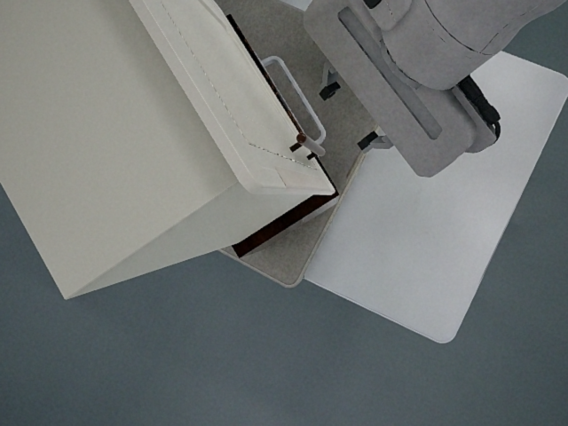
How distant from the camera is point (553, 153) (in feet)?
5.359

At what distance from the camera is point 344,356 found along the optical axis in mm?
1695

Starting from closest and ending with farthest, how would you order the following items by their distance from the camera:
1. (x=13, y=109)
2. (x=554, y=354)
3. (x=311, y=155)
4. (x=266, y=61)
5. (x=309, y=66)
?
(x=13, y=109), (x=311, y=155), (x=266, y=61), (x=309, y=66), (x=554, y=354)

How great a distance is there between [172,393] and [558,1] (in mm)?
1871

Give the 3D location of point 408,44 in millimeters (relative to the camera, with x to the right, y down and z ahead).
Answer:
(95, -128, 317)

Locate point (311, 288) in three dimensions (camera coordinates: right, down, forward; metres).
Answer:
(0.116, 0.314, 1.720)

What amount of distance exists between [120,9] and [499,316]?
68.87 inches

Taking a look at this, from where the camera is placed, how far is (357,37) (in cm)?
37.7

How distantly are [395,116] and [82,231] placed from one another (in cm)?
28.2

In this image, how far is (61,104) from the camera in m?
0.280

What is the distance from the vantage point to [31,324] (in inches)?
72.97

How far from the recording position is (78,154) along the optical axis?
0.915 ft

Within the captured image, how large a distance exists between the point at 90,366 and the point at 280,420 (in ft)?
2.817

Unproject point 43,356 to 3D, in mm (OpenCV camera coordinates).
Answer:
(-1062, 634, 1841)

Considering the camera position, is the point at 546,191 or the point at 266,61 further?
the point at 546,191

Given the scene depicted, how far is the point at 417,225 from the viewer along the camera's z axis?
0.861 metres

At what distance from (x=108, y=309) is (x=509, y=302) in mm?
1662

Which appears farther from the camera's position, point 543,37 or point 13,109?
point 543,37

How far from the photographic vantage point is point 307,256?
83.4 centimetres

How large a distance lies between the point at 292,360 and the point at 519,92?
1.299 metres

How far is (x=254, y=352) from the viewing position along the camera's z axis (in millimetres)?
1737

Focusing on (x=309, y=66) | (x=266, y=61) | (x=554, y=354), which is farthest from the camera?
(x=554, y=354)

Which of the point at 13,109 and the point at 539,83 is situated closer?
the point at 13,109
